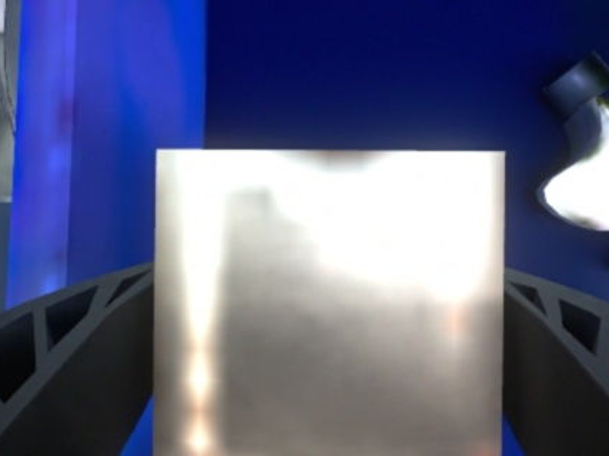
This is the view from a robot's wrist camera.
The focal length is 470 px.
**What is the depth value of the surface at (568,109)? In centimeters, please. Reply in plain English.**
Its depth is about 25.8cm.

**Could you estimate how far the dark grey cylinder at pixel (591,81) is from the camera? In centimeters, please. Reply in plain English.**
Around 24.5cm.

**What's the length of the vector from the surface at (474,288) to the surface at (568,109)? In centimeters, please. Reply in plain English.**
~22.0cm

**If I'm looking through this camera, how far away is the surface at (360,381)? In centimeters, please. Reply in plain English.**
The surface at (360,381) sits about 8.8cm away.

